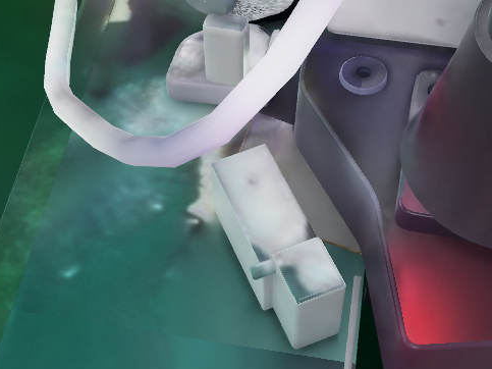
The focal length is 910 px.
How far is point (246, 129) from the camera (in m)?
0.905
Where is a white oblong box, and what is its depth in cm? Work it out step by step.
Pixel: (290, 246)
Opposite edges: (228, 157), (326, 338)
Apparent span = √((326 − 228)² + (338 − 157)²) = 206 px
Real span ≈ 17.4 cm
Distance from the camera = focal length × real span / apparent span = 910 × 17.4 / 206 = 76.9 cm
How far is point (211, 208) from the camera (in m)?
0.854
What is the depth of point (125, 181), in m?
0.879
